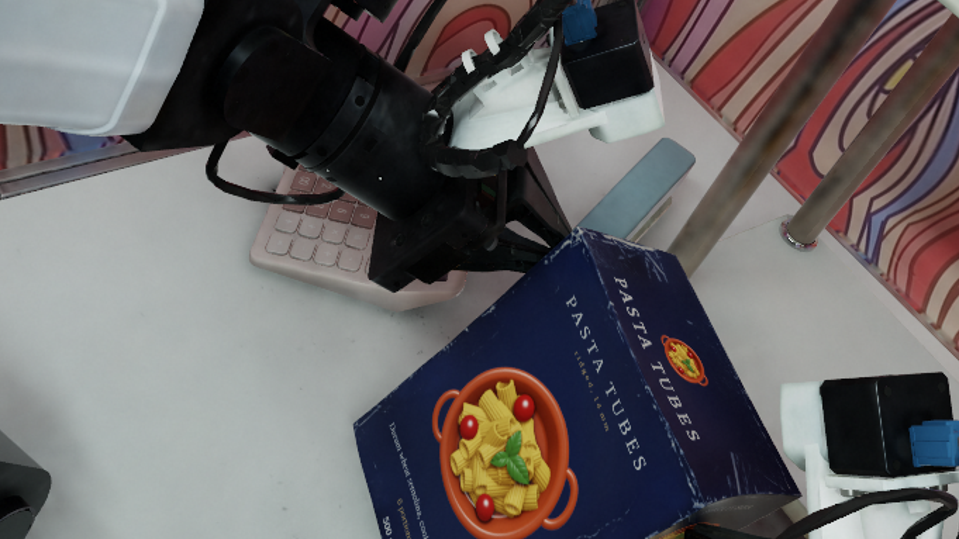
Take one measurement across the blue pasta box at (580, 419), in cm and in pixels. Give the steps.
Physical size ≈ 20.6 cm
Endpoints: (377, 526), (722, 345)
Size in the image = √((722 - 377)² + (526 - 345)²) = 390 px
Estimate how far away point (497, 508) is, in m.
0.458
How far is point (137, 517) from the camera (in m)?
0.513
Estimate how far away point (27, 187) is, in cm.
65.3
